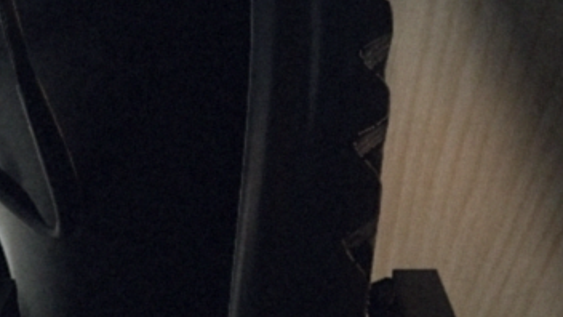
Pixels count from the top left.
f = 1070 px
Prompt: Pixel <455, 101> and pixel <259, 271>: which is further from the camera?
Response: pixel <455, 101>

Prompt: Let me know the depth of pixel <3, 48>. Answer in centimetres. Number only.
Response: 14.8

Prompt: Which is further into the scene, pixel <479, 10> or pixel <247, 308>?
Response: pixel <479, 10>

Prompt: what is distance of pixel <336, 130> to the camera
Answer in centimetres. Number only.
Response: 13.0

